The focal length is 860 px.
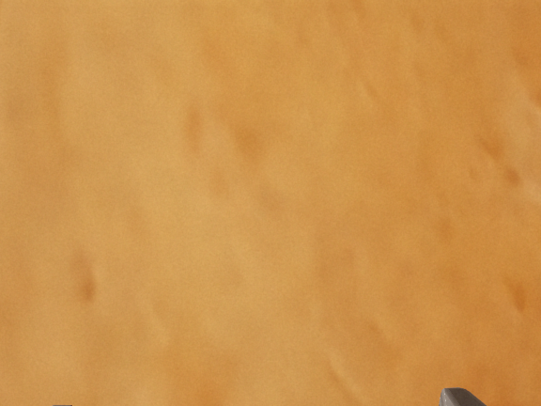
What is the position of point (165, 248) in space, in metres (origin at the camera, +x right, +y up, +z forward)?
(-0.027, -0.012, 0.224)

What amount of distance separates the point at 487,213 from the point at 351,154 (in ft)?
0.190

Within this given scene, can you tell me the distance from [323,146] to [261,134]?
0.021 metres

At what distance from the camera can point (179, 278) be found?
8.91 inches

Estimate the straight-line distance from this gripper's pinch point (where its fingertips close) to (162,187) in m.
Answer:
0.118

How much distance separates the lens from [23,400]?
0.206m

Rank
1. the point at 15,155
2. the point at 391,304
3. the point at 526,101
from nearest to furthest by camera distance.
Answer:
the point at 15,155, the point at 391,304, the point at 526,101

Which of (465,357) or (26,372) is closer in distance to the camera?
(26,372)

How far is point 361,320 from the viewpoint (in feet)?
0.845

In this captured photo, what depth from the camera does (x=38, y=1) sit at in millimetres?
205

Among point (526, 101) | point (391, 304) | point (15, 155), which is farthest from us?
point (526, 101)

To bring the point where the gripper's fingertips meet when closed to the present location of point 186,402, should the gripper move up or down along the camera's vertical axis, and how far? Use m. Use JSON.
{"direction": "down", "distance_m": 0.023}

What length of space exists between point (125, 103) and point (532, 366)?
6.62 inches

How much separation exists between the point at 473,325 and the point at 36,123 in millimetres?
155

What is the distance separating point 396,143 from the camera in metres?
0.262

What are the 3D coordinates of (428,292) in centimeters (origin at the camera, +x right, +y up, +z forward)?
(4.9, -2.8, 27.1)

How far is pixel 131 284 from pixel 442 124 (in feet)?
0.370

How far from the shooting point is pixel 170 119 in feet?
0.733

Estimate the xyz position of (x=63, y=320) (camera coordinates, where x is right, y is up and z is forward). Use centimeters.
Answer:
(-5.1, -2.9, 21.0)

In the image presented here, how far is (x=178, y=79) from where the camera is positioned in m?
0.224

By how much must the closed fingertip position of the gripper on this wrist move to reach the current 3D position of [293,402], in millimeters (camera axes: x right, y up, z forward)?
(8, -27, 133)

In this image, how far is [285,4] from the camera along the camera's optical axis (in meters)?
0.240

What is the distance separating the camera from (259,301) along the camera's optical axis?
0.784 ft

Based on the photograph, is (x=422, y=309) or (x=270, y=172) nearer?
(x=270, y=172)

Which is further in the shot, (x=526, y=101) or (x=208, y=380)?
(x=526, y=101)

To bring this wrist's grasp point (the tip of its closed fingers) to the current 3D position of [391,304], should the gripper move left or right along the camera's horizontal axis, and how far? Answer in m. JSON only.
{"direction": "right", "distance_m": 0.038}
